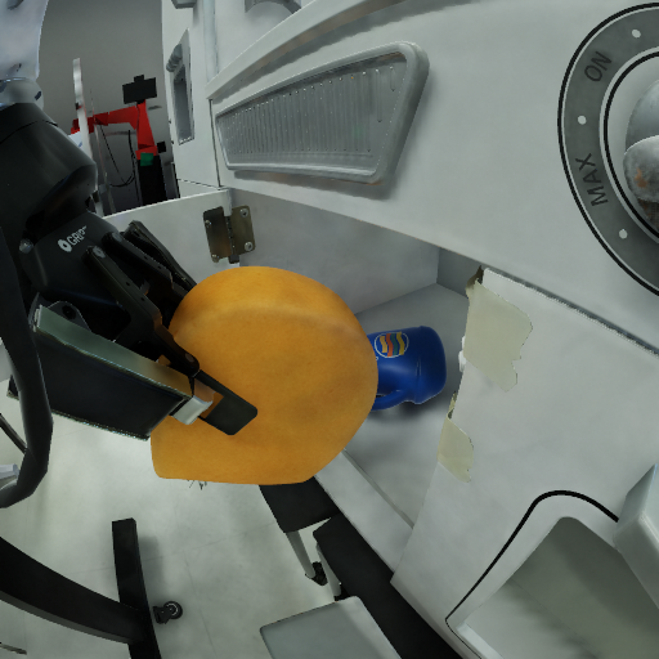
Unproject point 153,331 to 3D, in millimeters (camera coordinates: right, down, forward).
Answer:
(-66, 1, 113)

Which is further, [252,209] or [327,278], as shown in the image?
[327,278]

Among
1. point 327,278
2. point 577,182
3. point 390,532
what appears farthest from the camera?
point 327,278

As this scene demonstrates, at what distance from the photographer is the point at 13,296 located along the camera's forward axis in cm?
2.7

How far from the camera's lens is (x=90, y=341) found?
3.06 inches

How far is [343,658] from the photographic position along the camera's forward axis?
0.327ft

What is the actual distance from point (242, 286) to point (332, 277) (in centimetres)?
23.0

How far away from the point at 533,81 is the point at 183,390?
13.1cm

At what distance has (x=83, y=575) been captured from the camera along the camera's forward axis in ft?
1.822

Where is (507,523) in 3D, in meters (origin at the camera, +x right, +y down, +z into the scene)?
(0.066, 0.072, 0.096)

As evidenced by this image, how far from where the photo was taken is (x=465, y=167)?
72 millimetres

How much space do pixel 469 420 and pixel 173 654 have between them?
889 millimetres

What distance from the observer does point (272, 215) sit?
291 millimetres

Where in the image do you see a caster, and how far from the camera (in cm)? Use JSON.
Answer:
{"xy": [167, 613], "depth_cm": 51.0}

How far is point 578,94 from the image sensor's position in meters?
0.040

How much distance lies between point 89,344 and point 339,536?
35.4 centimetres

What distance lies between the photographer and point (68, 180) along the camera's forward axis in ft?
0.279

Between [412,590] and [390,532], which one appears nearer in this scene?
[412,590]
